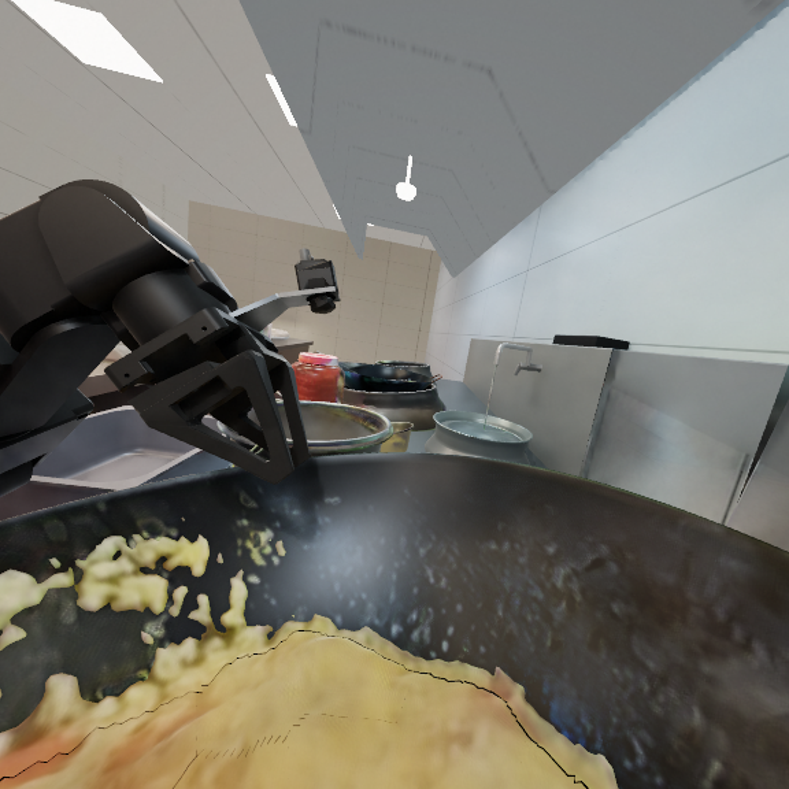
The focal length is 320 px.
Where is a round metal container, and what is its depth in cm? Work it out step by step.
Pixel: (508, 430)
Endpoints: (434, 415), (531, 439)
Size in the image = √((531 − 434)² + (439 − 415)²) = 100 px
Actual size ≈ 34.6 cm
Depth = focal length × actual size / size in the image = 320 × 34.6 / 100 = 110.7 cm
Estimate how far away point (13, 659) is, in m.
0.194
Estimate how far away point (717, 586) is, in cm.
22.0
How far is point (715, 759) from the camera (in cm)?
18.1
